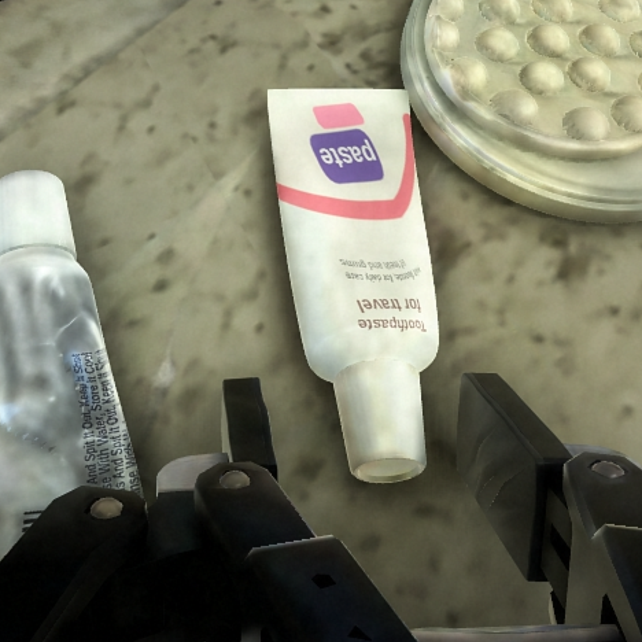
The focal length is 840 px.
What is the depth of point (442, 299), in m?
0.195
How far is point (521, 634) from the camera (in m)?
0.092
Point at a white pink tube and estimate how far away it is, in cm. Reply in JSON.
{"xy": [372, 296], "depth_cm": 17.0}
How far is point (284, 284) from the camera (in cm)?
19.5
